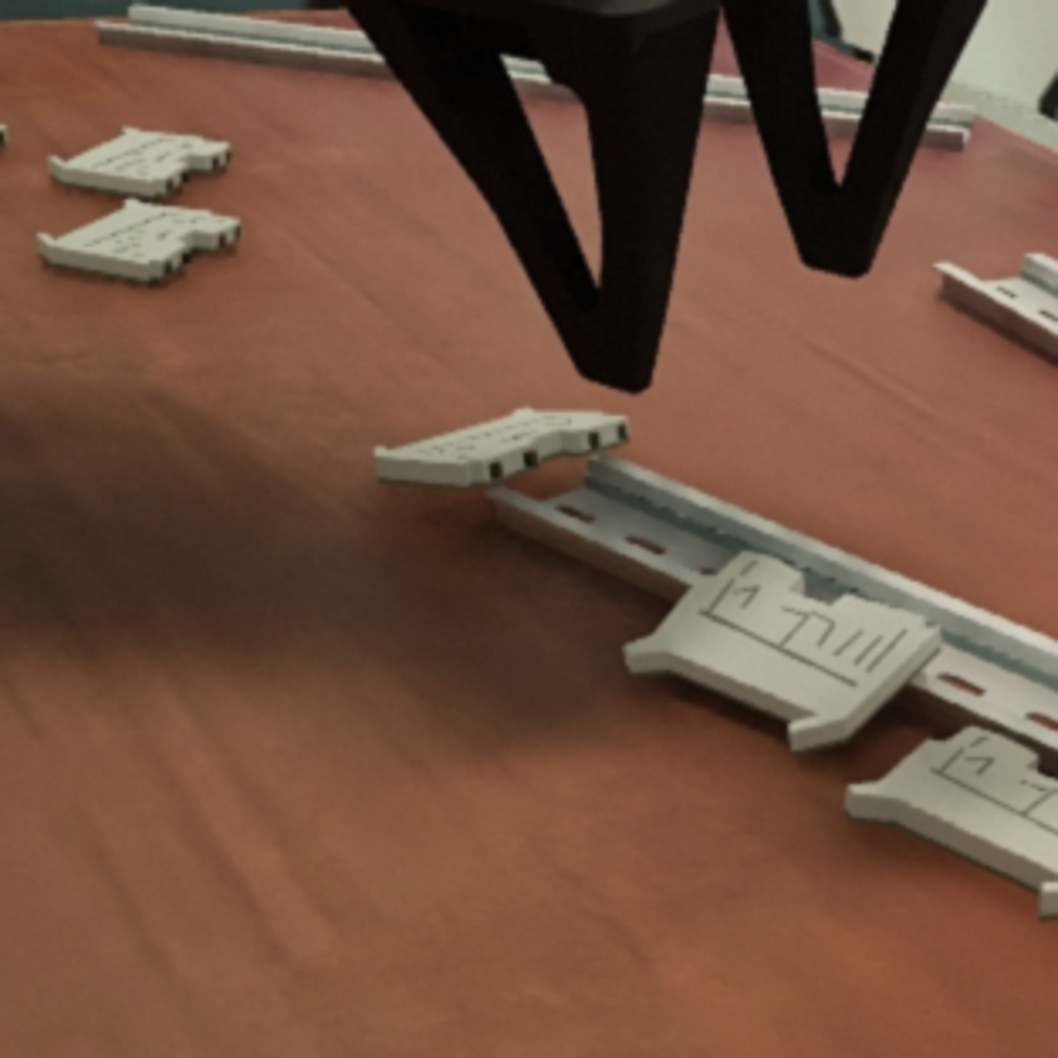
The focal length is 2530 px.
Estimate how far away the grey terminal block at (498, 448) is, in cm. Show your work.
Physical size ≈ 5.4 cm
Edges: (379, 480), (627, 415)
Apparent size = √((627 - 379)² + (480 - 415)²) = 256 px
Depth = focal length × physical size / apparent size = 2530 × 5.4 / 256 = 53.4 cm
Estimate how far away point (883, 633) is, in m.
0.446
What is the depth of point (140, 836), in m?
0.396
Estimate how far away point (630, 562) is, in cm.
48.7
